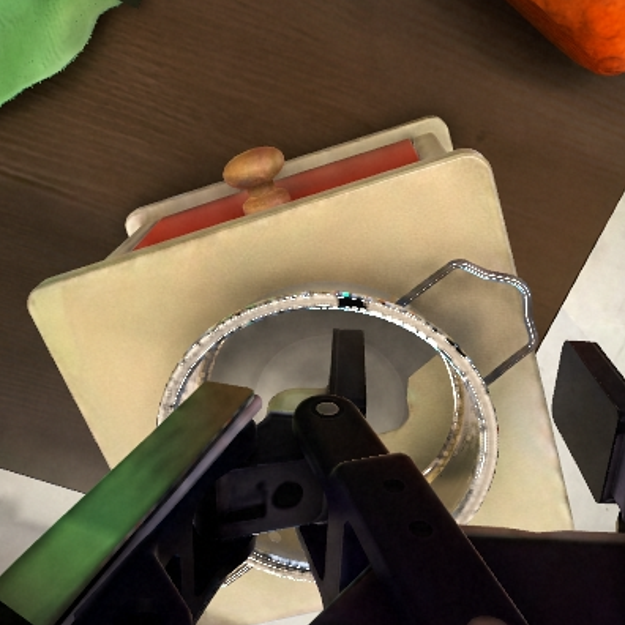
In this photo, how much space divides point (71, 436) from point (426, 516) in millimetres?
316

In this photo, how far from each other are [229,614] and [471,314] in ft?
0.490

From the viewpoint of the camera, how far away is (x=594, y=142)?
11.65 inches

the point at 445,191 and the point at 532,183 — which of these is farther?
the point at 532,183

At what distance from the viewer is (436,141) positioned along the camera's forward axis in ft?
0.874

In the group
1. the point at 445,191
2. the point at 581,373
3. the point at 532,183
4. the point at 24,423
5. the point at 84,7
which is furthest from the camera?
the point at 24,423

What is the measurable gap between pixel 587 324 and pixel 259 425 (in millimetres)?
1064

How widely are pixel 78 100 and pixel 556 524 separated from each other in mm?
257

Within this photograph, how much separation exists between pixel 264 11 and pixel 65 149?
106mm

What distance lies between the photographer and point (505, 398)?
0.220 meters

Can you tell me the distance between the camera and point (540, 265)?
318 mm

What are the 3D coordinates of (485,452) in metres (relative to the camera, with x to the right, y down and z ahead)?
(0.050, 0.040, 0.196)

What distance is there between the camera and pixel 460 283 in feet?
0.682

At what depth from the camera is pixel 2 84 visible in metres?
0.293

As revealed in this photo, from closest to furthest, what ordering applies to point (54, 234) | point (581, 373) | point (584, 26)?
point (581, 373)
point (584, 26)
point (54, 234)

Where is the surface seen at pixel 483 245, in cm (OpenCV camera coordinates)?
(5.1, -2.0, 20.3)

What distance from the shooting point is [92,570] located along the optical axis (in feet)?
0.263

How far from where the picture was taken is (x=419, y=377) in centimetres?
22.0

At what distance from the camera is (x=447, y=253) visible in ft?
0.672

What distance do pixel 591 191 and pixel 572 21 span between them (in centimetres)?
9.0

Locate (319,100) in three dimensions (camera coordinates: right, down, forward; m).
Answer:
(0.003, -0.090, 0.296)

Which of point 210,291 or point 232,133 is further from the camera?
point 232,133

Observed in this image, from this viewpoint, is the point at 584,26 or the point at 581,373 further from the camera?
the point at 584,26
